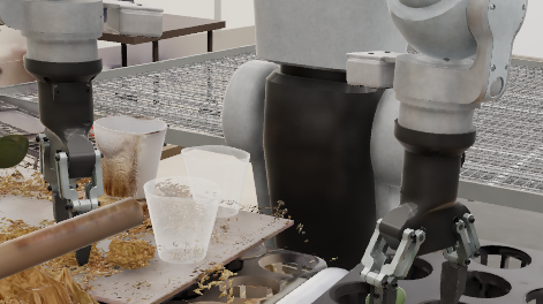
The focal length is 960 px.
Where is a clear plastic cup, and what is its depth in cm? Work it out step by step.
Position in the image: (186, 204)
Opposite edges: (151, 219), (215, 219)
Span in the image = 215 - 151 = 64 px
Real span ≈ 6.4 cm
Depth = focal length · real span / span in the image = 960 · 6.4 / 64 = 96.0 cm
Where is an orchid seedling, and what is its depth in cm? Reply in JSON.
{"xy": [2, 157], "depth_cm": 116.8}
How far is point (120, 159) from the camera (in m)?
1.064
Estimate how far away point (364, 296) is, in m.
1.023
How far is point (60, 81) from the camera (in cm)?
86.9
